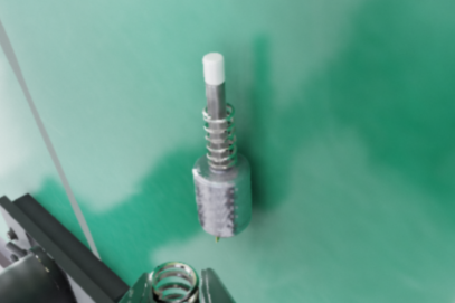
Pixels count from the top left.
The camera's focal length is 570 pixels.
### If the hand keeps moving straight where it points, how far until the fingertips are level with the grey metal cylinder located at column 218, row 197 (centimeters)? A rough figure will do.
7 centimeters more.

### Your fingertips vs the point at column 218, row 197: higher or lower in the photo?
In the photo, the fingertips appear lower than the point at column 218, row 197.

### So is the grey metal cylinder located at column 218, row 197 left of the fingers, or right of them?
Right, that's it.

